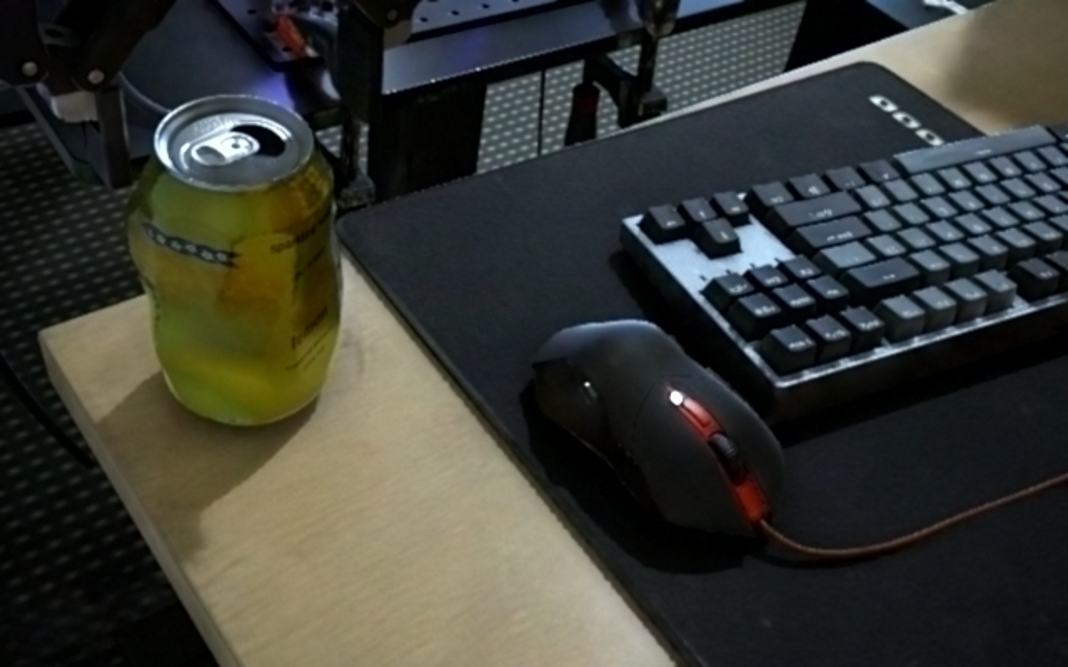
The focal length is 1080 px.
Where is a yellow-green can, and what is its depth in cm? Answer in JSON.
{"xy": [249, 230], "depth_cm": 36.8}
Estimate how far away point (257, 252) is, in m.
0.38
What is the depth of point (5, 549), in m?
1.25
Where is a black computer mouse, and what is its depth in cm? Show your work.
Pixel: (680, 432)
Edge pixels: (564, 330), (762, 520)
Span in the image = sqrt((762 - 564)**2 + (520 - 330)**2) = 274 px
Real span ~ 11.6 cm
Depth = focal length * real span / span in the image = 1080 * 11.6 / 274 = 45.7 cm
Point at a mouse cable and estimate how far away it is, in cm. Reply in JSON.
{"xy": [997, 504], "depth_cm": 45.2}
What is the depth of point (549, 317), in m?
0.50
